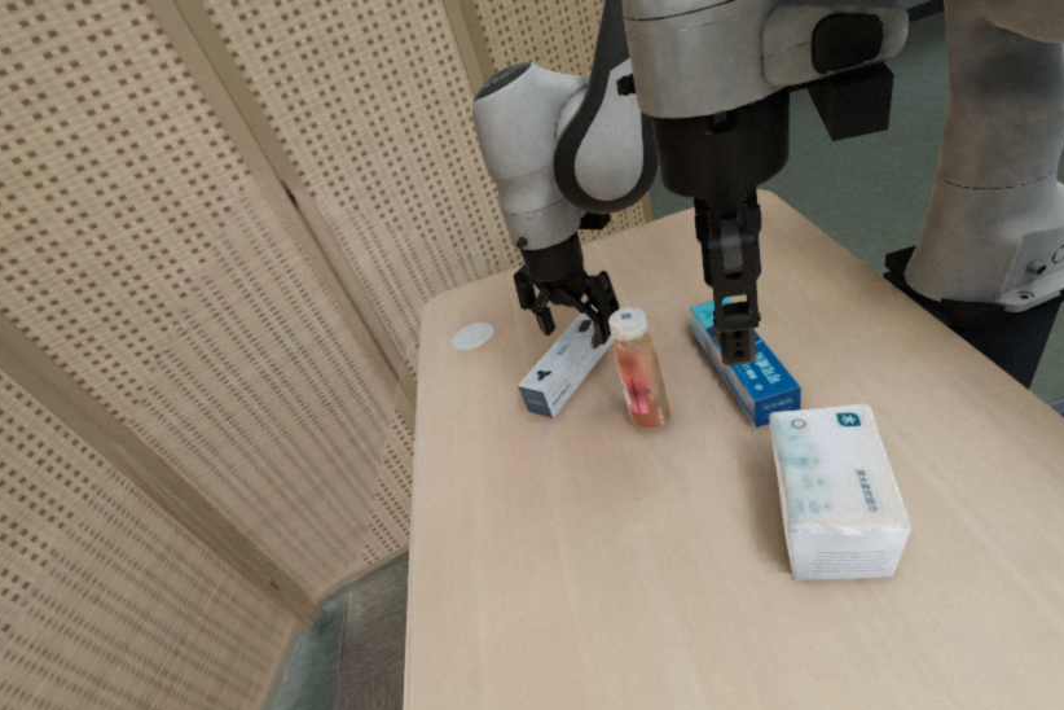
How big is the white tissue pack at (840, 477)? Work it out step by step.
Physical span ≈ 16.0 cm
Opposite edges: (831, 407), (854, 579)
Apparent span = √((854 − 831)² + (579 − 407)²) = 174 px
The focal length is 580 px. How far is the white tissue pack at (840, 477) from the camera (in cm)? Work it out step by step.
Depth = focal length × physical span / apparent span = 580 × 16.0 / 174 = 53.3 cm
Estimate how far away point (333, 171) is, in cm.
105.8
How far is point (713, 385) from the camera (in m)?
0.739
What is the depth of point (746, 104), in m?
0.288
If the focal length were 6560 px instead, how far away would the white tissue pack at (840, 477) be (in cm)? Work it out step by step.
Depth = focal length × physical span / apparent span = 6560 × 16.0 / 174 = 603.2 cm
